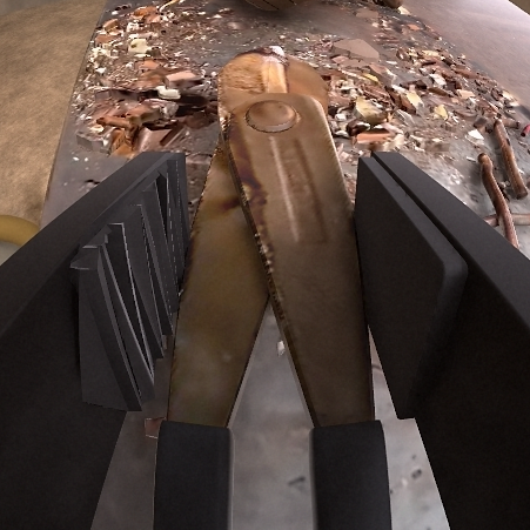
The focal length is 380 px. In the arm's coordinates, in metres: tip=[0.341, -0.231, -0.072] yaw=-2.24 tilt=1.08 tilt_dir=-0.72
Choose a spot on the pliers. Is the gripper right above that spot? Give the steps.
Pliers: pixel (267, 169)
Where the gripper would land: (268, 225)
Gap right in the picture ≈ -0.001 m
Gap up in the picture ≈ 0.013 m
Picture right, in the arm's axes = (cos(yaw), sin(yaw)) = (cos(-2.24), sin(-2.24)) = (-0.620, -0.784)
Picture up, in the arm's axes = (-sin(yaw), cos(yaw)) = (0.784, -0.620)
Move = gap right × picture right + gap up × picture up = -0.001 × (-0.620, -0.784) + 0.013 × (0.784, -0.620) = (0.011, -0.007) m
New position = tip + move = (0.341, -0.231) + (0.011, -0.007) = (0.352, -0.238) m
Length of the move = √(0.011² + (-0.007)²) = 0.013 m
Lined up (within 0.02 m)? 0.013 < 0.02, so yes
